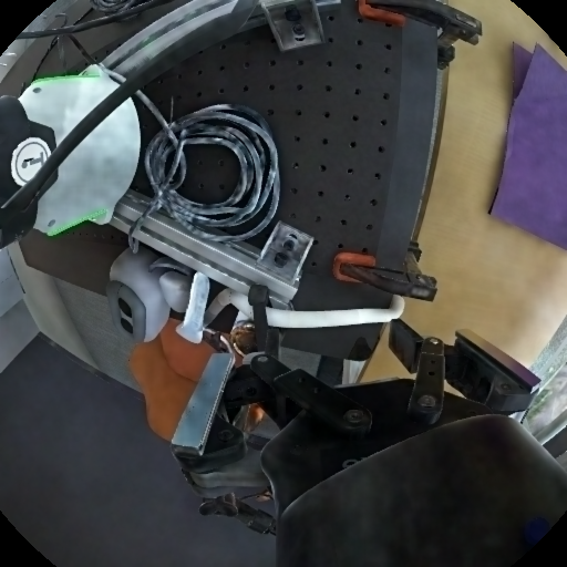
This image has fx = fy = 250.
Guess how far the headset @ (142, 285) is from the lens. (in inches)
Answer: About 10.8 in
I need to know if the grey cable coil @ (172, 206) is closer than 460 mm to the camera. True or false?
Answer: True
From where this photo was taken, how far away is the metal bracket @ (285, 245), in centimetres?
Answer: About 24.3 cm
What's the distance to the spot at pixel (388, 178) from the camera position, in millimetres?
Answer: About 199 mm
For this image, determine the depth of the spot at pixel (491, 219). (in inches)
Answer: About 11.0 in
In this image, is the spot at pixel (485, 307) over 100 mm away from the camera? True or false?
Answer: True
